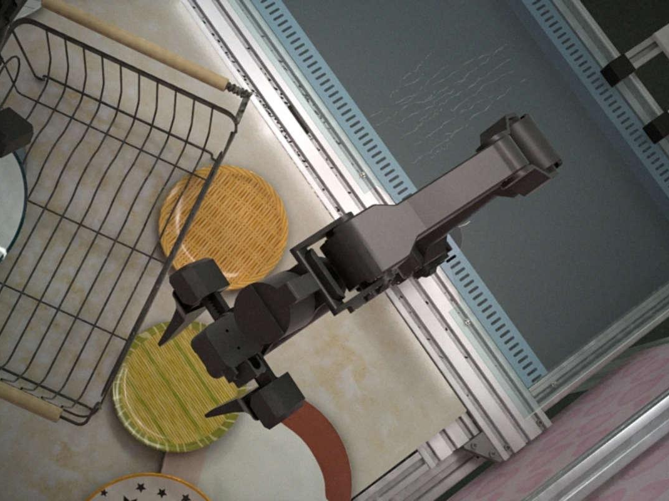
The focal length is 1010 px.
- Between pixel (x=509, y=123) and pixel (x=29, y=325), which is at greater depth?
- pixel (x=29, y=325)
- the depth at pixel (x=181, y=344)?
- 4.5 ft
- Determine the distance from pixel (x=134, y=196) to pixel (x=442, y=404).
- 1.7 ft
- How far is pixel (x=436, y=267) from where the picture was taken?
- 4.4 ft
- Compute the depth of pixel (x=185, y=356) in camera coordinates.
- 4.4 ft
- Measure how far pixel (x=436, y=267) and pixel (x=509, y=123) are from each other.
- 1.0 ft
- Pixel (x=29, y=325) is how far from pixel (x=181, y=344)?
- 0.7 ft
